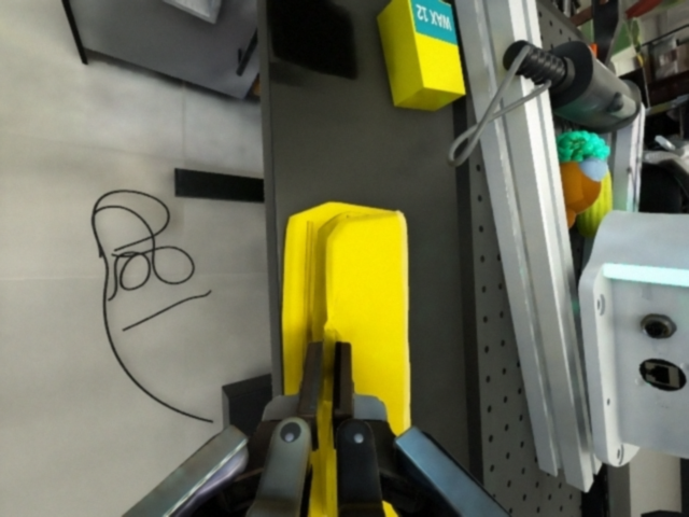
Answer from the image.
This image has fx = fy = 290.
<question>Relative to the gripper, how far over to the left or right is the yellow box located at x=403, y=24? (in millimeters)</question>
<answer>45 millimeters right.</answer>
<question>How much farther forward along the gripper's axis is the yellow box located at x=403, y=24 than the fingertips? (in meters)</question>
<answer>Roughly 0.133 meters.</answer>
